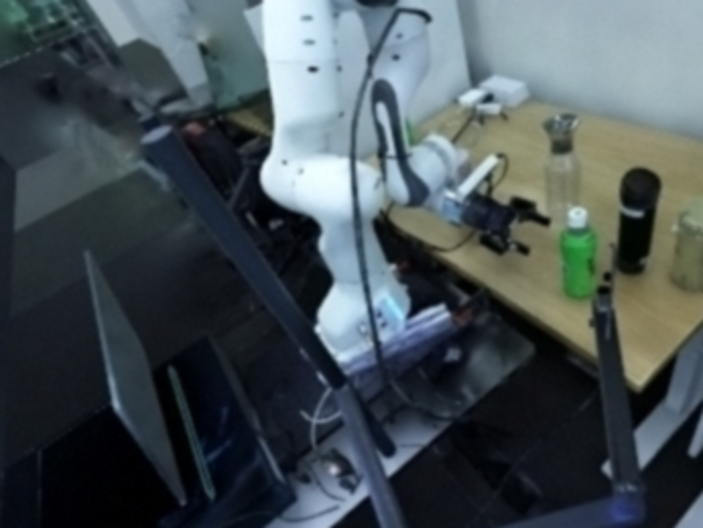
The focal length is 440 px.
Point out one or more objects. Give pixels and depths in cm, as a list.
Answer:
- clear glass carafe (561, 179): 94.4 cm
- white box (513, 96): 149.9 cm
- black thermos bottle (641, 232): 77.8 cm
- green tea bottle (580, 277): 81.5 cm

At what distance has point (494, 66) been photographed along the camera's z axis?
1723 millimetres

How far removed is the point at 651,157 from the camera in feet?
3.579

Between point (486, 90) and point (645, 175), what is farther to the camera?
point (486, 90)

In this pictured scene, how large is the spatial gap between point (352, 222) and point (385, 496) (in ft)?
1.286

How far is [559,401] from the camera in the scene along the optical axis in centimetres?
146.4

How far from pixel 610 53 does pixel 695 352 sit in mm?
915

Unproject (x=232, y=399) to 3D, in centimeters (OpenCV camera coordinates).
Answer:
(-22.5, 26.6, 90.3)

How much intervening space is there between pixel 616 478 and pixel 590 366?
18.34 inches

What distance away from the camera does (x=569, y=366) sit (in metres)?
1.539

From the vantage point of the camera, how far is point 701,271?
73.6 centimetres

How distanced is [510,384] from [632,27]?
1.219 m

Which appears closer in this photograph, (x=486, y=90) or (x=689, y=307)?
(x=689, y=307)

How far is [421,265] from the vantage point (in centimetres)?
113.1

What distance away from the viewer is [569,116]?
0.916 meters

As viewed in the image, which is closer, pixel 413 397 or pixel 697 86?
pixel 413 397

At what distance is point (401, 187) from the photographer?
2.879 feet

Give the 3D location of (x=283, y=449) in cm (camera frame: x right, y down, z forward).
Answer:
(-12.1, 34.9, 84.6)
